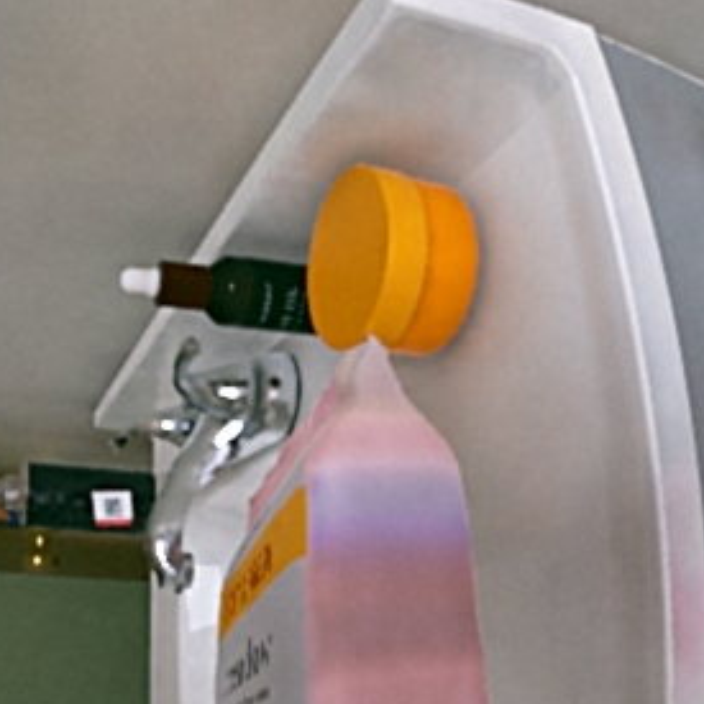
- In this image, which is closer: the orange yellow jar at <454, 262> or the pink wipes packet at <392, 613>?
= pink wipes packet
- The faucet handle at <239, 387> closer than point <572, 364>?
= No
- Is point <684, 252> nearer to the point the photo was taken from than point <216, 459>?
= Yes
